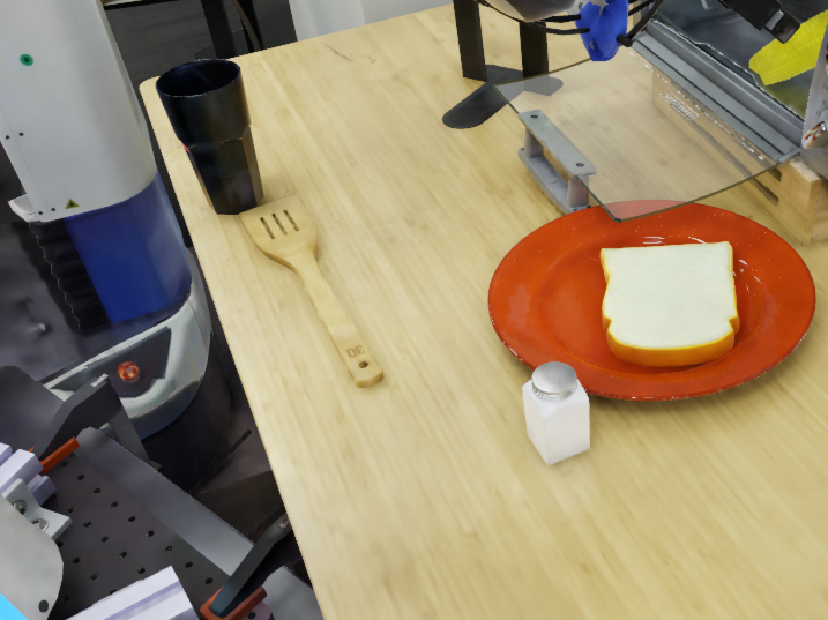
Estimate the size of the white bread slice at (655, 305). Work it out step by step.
Physical size ≈ 10.4 cm
Edges: (601, 309), (736, 301)
Size in pixels = √((736 − 601)² + (309 − 301)²) = 135 px
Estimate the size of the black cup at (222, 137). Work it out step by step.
Physical size ≈ 14.4 cm
Edges: (190, 61), (253, 207)
Size in pixels = √((253 − 190)² + (207 − 61)²) = 159 px
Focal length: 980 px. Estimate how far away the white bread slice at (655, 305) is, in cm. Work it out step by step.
Depth = focal length × physical size / size in pixels = 980 × 10.4 / 135 = 75.5 cm
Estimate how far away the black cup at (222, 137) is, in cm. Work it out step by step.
Depth = focal length × physical size / size in pixels = 980 × 14.4 / 159 = 88.8 cm
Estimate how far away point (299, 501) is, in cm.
67.9
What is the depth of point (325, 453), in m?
0.711
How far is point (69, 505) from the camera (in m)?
0.802
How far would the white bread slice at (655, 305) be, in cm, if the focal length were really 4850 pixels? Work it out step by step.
Depth = focal length × physical size / size in pixels = 4850 × 10.4 / 135 = 373.6 cm
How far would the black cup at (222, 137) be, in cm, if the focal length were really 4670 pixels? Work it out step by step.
Depth = focal length × physical size / size in pixels = 4670 × 14.4 / 159 = 422.9 cm
